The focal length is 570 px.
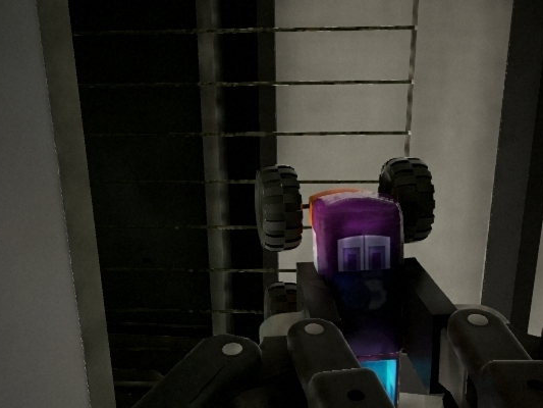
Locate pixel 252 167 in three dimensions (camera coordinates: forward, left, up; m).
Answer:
(0.332, 0.011, 0.021)

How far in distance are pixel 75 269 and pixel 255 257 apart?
17.6cm

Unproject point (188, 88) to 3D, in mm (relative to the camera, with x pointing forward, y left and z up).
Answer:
(329, 48, 67)

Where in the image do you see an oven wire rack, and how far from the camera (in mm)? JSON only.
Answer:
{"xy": [409, 82], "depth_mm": 262}

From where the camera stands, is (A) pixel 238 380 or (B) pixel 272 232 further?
(B) pixel 272 232

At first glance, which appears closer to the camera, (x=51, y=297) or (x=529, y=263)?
(x=51, y=297)

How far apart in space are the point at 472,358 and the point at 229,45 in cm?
24.0

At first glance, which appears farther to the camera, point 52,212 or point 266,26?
point 266,26

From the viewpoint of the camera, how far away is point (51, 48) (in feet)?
0.535

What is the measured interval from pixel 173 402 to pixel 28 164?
0.290 ft

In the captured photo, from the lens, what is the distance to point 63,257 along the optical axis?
16.5 centimetres

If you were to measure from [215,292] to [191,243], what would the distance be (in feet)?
0.122

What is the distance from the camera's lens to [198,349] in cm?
11.7

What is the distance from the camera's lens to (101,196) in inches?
13.99

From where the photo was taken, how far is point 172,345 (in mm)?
365

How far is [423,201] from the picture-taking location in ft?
0.548

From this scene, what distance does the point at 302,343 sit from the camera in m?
0.118

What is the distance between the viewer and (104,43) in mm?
326
